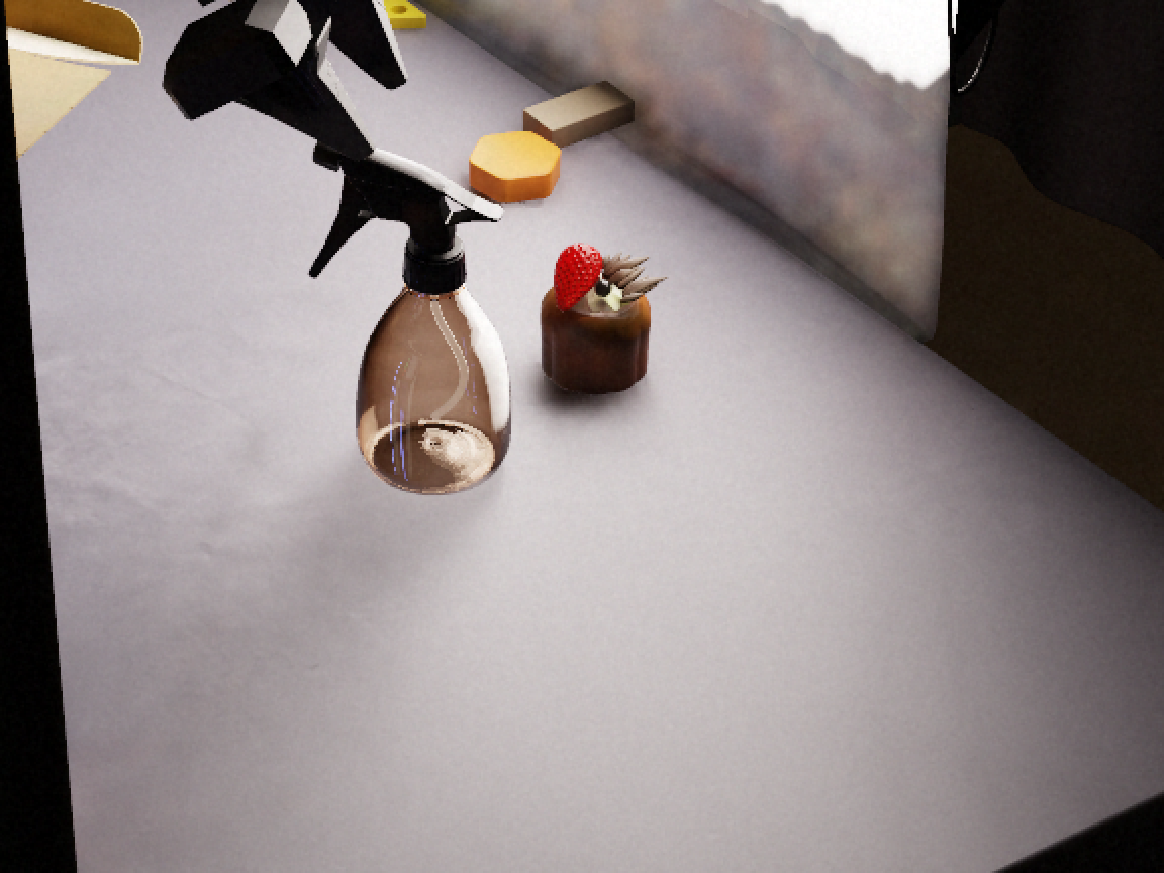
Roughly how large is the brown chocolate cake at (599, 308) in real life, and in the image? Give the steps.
True size ~ 7.0 cm
Edges: (582, 392), (610, 258)
Size in the image = sqrt((610 - 582)**2 + (392 - 258)**2) = 137 px
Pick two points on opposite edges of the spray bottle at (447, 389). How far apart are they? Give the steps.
True size ~ 7.4 cm
Edges: (357, 389), (510, 389)
Size in the image = 510 - 357 = 153 px
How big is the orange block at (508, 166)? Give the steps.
True size ~ 4.9 cm
Edges: (469, 166), (559, 166)
Size in the image = 559 - 469 = 90 px
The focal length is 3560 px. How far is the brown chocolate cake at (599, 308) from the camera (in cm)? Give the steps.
Distance = focal length * true size / size in the image = 3560 * 7.0 / 137 = 181.9 cm
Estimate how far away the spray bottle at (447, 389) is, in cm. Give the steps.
Distance = focal length * true size / size in the image = 3560 * 7.4 / 153 = 172.2 cm
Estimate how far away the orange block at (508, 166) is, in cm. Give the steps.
Distance = focal length * true size / size in the image = 3560 * 4.9 / 90 = 193.8 cm
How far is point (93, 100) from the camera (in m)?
2.014
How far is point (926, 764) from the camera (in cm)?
159.8
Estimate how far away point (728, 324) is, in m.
1.868
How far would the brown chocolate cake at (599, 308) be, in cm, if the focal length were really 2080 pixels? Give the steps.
Distance = focal length * true size / size in the image = 2080 * 7.0 / 137 = 106.3 cm
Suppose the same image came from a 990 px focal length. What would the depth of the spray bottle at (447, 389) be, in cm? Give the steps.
Distance = focal length * true size / size in the image = 990 * 7.4 / 153 = 47.9 cm
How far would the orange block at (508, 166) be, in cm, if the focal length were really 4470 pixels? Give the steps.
Distance = focal length * true size / size in the image = 4470 * 4.9 / 90 = 243.4 cm
